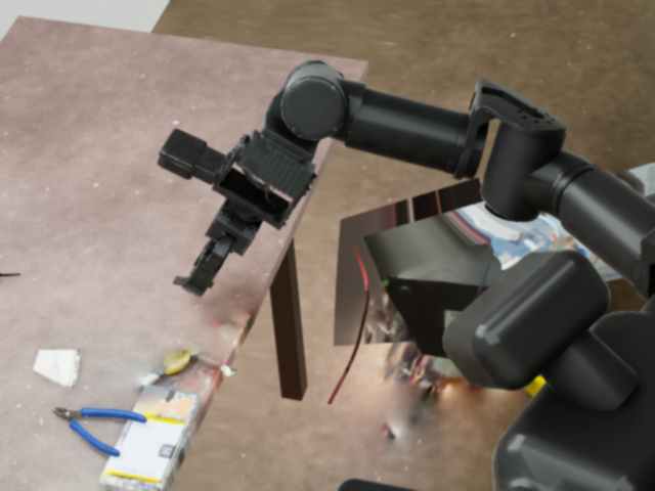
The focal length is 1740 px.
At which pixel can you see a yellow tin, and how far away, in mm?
(180, 362), 2204 mm

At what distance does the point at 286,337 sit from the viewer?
3074 millimetres

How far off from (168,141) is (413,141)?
0.30 metres

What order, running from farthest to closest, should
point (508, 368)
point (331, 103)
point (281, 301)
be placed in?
point (281, 301) > point (331, 103) > point (508, 368)

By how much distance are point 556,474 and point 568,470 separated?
12mm

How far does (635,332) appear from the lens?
1724 millimetres

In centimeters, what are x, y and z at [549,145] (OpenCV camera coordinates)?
(25.3, -11.4, 198.4)

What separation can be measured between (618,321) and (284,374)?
146.3cm

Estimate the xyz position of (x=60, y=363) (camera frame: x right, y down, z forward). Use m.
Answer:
(-0.341, 0.151, 2.224)

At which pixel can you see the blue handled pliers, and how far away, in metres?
(62, 413), 2.159 metres

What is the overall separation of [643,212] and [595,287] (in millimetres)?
291

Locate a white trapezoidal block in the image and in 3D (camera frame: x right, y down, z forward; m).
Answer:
[63,366], at (-0.337, 0.155, 2.219)

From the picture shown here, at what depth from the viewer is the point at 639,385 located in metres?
1.67

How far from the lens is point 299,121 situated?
201.9cm

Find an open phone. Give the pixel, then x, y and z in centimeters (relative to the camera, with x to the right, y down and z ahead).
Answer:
[144,444], at (-22.2, 24.2, 211.5)

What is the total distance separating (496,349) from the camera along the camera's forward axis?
1.61 metres

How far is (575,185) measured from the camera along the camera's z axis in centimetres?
196.8

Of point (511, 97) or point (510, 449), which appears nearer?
point (510, 449)

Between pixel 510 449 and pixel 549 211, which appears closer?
pixel 510 449

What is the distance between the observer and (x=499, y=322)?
5.309 ft

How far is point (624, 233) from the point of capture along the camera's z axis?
1.90m
